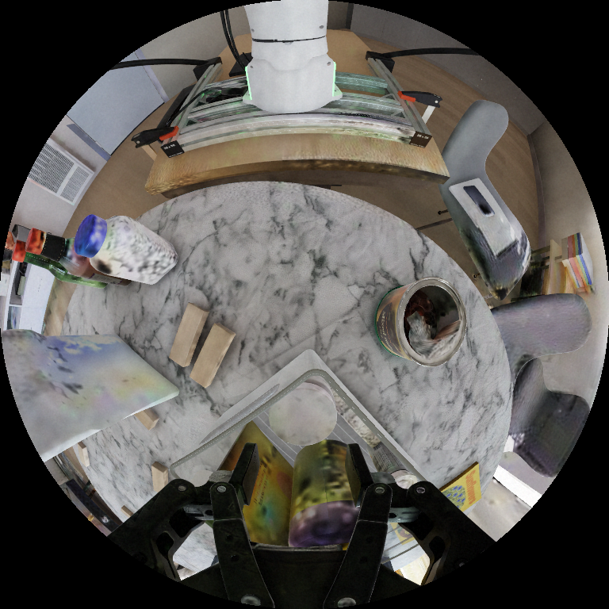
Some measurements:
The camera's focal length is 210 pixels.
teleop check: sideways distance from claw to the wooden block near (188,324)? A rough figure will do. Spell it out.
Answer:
Thirteen centimetres to the left
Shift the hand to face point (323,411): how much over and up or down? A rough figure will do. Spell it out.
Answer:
One centimetre to the right, two centimetres up
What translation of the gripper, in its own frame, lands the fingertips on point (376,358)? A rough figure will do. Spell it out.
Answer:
Nine centimetres to the right, three centimetres up, twelve centimetres forward
